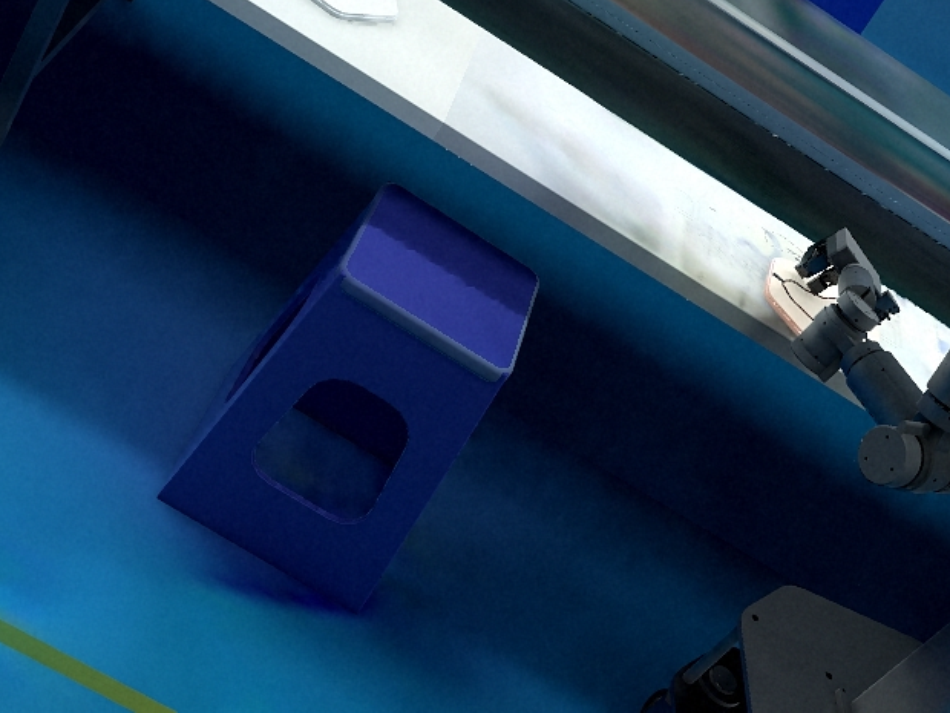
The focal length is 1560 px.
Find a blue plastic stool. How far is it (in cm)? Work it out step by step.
Location: (402, 396)
Endpoints: (253, 554), (463, 225)
Apparent span = √((463 - 253)² + (554 - 225)²) = 390 px
Real span ≈ 62.2 cm
Depth = focal length × real span / apparent span = 1560 × 62.2 / 390 = 248.8 cm
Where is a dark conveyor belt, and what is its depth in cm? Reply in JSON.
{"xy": [555, 49], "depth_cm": 263.9}
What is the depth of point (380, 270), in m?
2.273
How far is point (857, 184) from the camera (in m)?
2.931
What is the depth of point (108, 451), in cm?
248.9
